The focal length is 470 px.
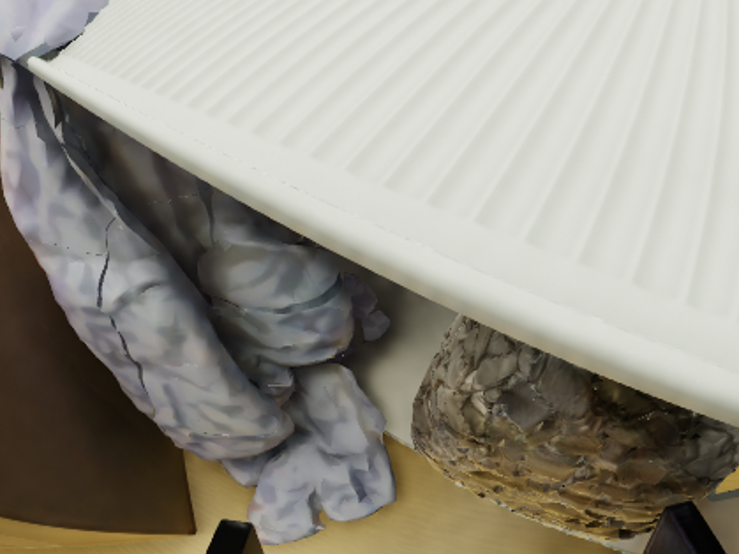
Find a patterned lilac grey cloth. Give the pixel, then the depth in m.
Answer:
(101,207), 0.189 m

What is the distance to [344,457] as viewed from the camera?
0.302 m

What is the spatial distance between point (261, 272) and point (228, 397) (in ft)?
0.229

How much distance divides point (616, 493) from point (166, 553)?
0.332 meters

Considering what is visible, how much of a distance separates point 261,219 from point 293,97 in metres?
0.202

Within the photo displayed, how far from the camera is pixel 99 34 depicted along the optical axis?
110 millimetres

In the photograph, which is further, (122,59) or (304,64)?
(122,59)

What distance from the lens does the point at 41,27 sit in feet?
0.347

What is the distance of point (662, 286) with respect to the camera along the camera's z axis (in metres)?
0.043

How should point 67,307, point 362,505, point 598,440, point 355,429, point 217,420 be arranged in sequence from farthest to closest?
point 355,429 → point 362,505 → point 217,420 → point 67,307 → point 598,440

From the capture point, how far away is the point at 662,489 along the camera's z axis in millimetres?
120

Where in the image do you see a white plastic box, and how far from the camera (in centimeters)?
[664, 101], 5.6 centimeters

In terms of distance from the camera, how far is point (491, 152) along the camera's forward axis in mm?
57

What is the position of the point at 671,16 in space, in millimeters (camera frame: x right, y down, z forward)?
(58, -48, 67)

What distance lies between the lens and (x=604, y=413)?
121mm

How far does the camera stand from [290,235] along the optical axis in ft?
0.931

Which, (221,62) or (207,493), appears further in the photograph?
(207,493)

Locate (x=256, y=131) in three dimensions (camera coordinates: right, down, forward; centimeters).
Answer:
(-1.7, -2.1, 6.8)

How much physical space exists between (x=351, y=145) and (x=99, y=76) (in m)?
0.074
